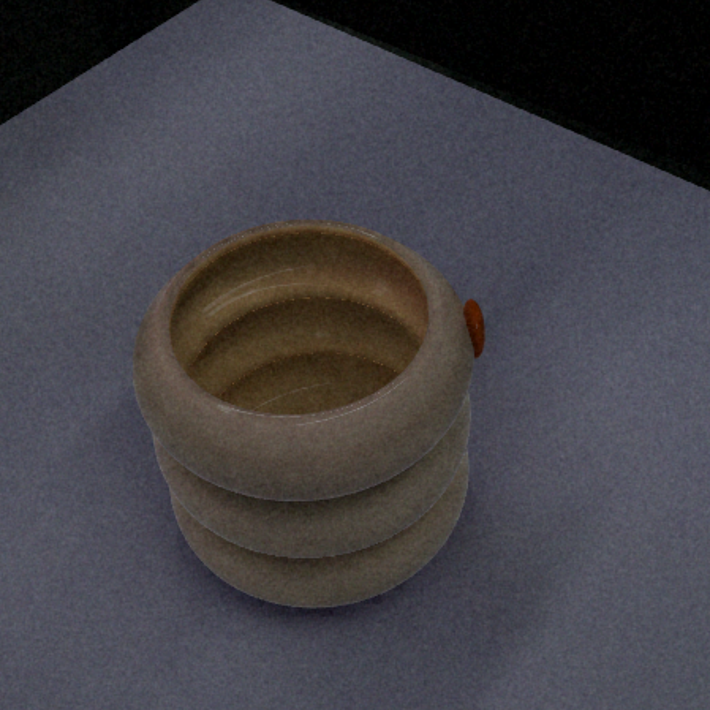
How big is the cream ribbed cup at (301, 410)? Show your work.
Physical size ≈ 12.7 cm
Endpoints: (278, 603), (324, 220)
Size in pixels = sqrt((324 - 278)^2 + (603 - 220)^2) = 386 px
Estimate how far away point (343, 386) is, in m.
0.43
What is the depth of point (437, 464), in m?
0.34
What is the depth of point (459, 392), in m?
0.33
